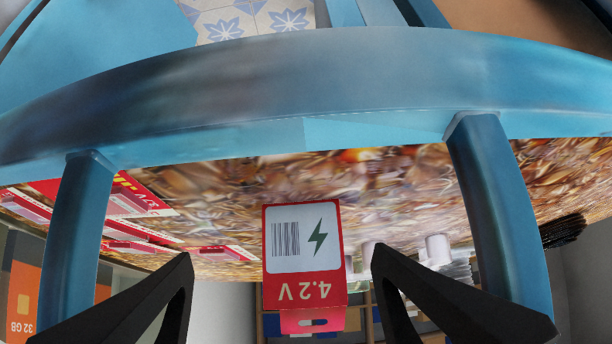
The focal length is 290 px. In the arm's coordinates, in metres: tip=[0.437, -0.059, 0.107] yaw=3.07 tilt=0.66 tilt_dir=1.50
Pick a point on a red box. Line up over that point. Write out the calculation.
Red box: pixel (321, 288)
Going straight down, the gripper lands at: (278, 147)
Offset right in the image ≈ 0.026 m
Offset up in the image ≈ -0.069 m
Image right, in the arm's axes = (cos(yaw), sin(yaw)) = (cos(3.07), sin(3.07)) = (-0.997, 0.072)
Image up, in the arm's axes = (-sin(yaw), cos(yaw)) = (-0.072, -0.997)
Move = offset right · image right + offset up · image up = 0.026 · (-0.997, 0.072) + (-0.069) · (-0.072, -0.997) = (-0.021, 0.071) m
Target = tip + move = (0.437, -0.059) + (-0.021, 0.071) = (0.416, 0.012) m
Length of the move = √((-0.021)² + 0.071²) = 0.074 m
Lined up before moving (within 0.02 m)? 0.074 ≥ 0.02, so no
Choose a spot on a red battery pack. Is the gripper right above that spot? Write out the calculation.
Red battery pack: pixel (114, 244)
Going straight down, the gripper lands at: (278, 147)
Offset right in the image ≈ -0.188 m
Offset up in the image ≈ -0.172 m
Image right, in the arm's axes = (cos(yaw), sin(yaw)) = (cos(3.07), sin(3.07)) = (-0.997, 0.072)
Image up, in the arm's axes = (-sin(yaw), cos(yaw)) = (-0.072, -0.997)
Move = offset right · image right + offset up · image up = -0.188 · (-0.997, 0.072) + (-0.172) · (-0.072, -0.997) = (0.200, 0.158) m
Target = tip + move = (0.437, -0.059) + (0.200, 0.158) = (0.637, 0.099) m
Length of the move = √(0.200² + 0.158²) = 0.255 m
Lined up (within 0.02 m)? 0.255 ≥ 0.02, so no
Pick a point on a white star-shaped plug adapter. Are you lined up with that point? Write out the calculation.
White star-shaped plug adapter: pixel (430, 260)
Going straight down, the gripper lands at: (278, 147)
Offset right in the image ≈ 0.197 m
Offset up in the image ≈ -0.221 m
Image right, in the arm's axes = (cos(yaw), sin(yaw)) = (cos(3.07), sin(3.07)) = (-0.997, 0.072)
Image up, in the arm's axes = (-sin(yaw), cos(yaw)) = (-0.072, -0.997)
Move = offset right · image right + offset up · image up = 0.197 · (-0.997, 0.072) + (-0.221) · (-0.072, -0.997) = (-0.180, 0.235) m
Target = tip + move = (0.437, -0.059) + (-0.180, 0.235) = (0.257, 0.176) m
Length of the move = √((-0.180)² + 0.235²) = 0.296 m
Lined up (within 0.02 m)? 0.296 ≥ 0.02, so no
